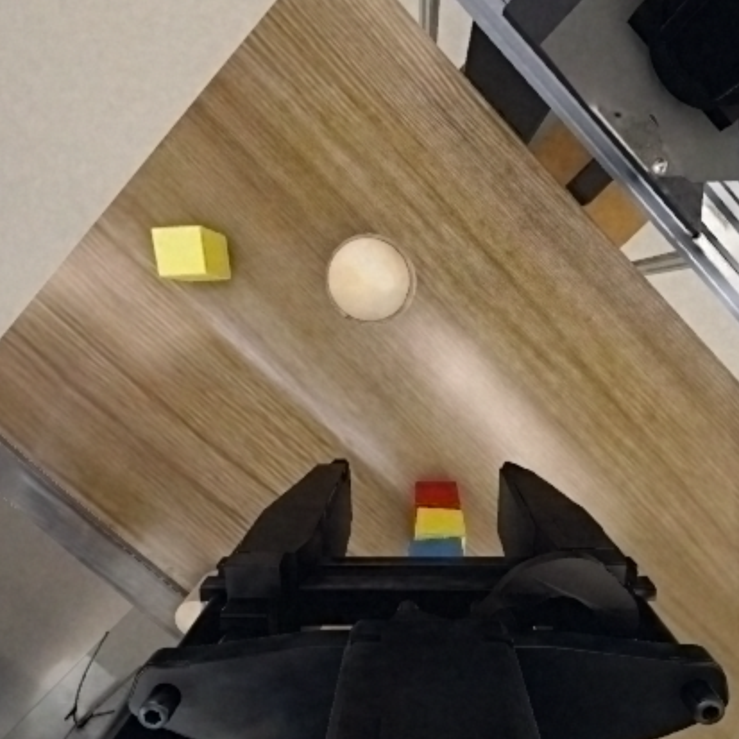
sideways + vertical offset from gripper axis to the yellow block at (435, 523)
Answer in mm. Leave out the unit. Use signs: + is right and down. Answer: [+9, +64]
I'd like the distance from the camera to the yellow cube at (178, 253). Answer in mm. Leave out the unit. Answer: 214
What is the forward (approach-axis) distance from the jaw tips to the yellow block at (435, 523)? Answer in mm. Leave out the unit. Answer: 81
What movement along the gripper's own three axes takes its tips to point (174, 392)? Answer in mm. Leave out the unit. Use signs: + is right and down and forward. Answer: [-178, -5, +132]
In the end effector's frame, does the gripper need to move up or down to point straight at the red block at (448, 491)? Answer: down
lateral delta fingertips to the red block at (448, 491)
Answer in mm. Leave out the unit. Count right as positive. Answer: +19
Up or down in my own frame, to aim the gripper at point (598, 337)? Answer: up
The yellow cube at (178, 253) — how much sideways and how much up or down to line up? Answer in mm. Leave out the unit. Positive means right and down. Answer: [-147, -98]
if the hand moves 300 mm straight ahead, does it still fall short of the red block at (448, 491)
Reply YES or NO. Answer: NO
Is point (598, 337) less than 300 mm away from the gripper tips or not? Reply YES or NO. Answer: YES
